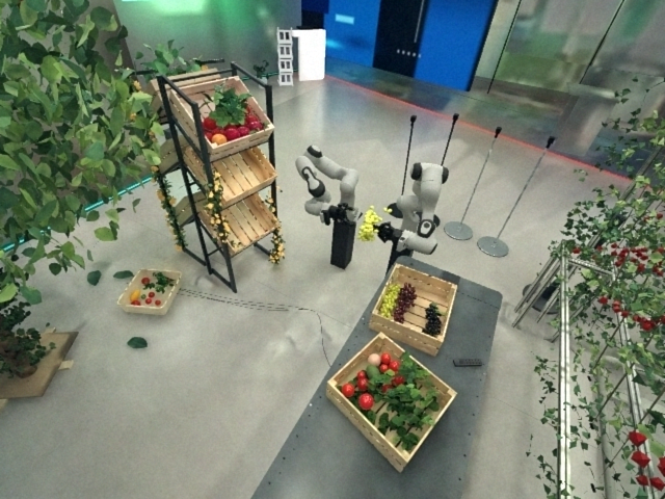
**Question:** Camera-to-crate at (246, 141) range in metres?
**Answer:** 1.93

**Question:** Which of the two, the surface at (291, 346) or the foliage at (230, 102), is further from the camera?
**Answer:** surface at (291, 346)

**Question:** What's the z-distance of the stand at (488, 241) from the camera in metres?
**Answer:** 3.22

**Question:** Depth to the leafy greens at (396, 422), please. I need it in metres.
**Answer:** 1.40

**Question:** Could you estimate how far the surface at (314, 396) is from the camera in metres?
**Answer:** 1.53

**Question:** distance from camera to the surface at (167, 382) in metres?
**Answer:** 2.02

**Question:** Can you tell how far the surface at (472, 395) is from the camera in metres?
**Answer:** 1.58

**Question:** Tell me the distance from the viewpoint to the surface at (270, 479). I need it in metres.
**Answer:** 1.28

